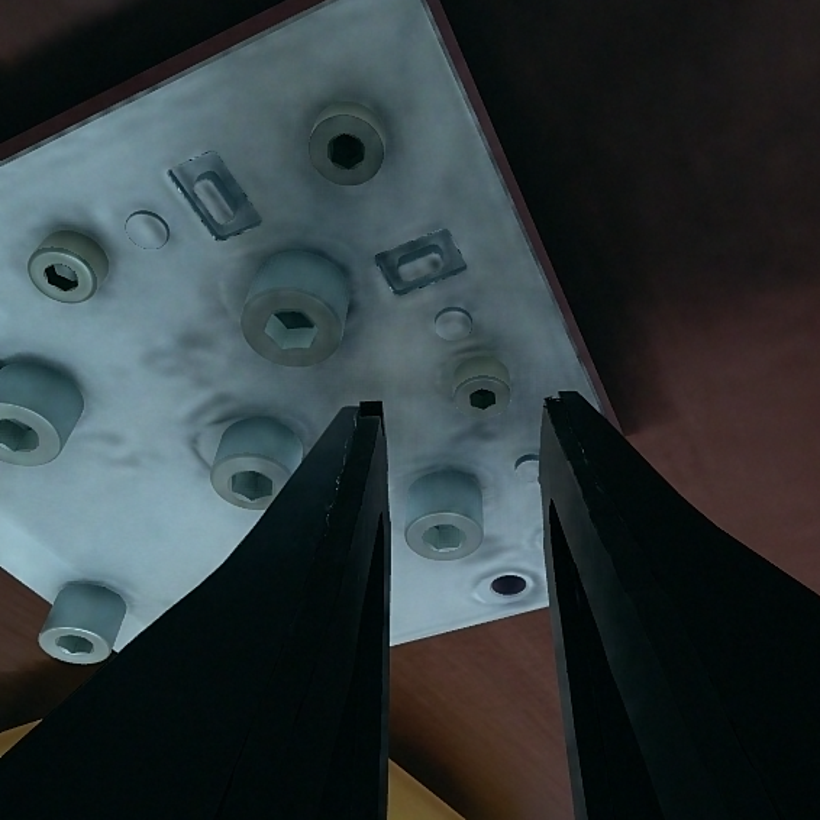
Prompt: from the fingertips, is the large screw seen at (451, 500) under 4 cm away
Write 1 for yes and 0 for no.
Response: 1

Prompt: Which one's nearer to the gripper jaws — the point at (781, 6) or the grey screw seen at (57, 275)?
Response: The grey screw seen at (57, 275)

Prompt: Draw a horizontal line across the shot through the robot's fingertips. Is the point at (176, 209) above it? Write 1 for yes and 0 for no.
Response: 1

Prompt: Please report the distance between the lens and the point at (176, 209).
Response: ~9.2 cm

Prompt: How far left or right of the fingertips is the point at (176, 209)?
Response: Left: 3.4 cm

